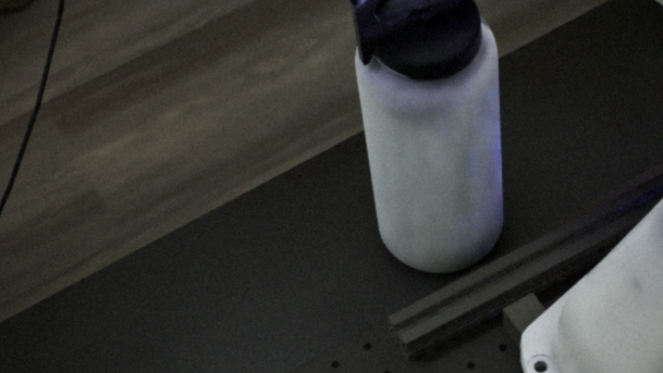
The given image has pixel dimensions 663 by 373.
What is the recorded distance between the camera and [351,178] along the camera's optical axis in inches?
50.08

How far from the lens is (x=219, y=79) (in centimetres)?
229.0

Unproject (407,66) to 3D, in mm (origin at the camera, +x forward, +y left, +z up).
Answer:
(1039, -46, 72)

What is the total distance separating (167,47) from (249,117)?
0.171 m

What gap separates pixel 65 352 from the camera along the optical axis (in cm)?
121.5

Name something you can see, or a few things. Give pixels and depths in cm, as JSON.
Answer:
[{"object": "white bottle", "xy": [432, 198], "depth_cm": 113.5}]

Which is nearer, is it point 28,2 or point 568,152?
point 568,152

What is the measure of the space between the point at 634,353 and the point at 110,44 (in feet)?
4.647

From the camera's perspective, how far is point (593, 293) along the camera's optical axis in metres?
1.072

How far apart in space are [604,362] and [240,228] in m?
0.318

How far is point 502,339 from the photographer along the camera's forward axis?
117.3 cm

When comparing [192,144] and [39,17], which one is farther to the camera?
[39,17]

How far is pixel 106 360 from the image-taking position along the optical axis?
1208 millimetres

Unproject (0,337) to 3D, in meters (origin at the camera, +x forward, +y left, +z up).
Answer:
(1.227, 0.235, -0.107)

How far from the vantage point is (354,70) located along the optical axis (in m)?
2.277

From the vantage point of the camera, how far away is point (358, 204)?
49.55 inches

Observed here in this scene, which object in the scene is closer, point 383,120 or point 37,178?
point 383,120

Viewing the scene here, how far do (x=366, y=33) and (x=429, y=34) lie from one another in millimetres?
39
